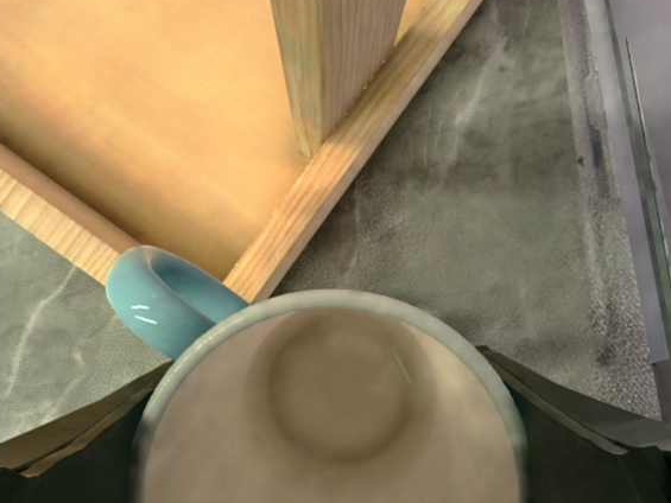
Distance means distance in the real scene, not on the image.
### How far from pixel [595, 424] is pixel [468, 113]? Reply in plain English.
Best guess: 20.8 centimeters.

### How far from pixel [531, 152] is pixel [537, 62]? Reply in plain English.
Best guess: 4.4 centimeters.

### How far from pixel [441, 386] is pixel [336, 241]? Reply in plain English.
Best guess: 10.6 centimeters.

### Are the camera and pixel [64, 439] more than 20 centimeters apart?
no

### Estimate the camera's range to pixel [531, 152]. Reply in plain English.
About 26.8 centimeters.

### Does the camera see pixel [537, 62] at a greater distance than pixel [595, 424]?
yes

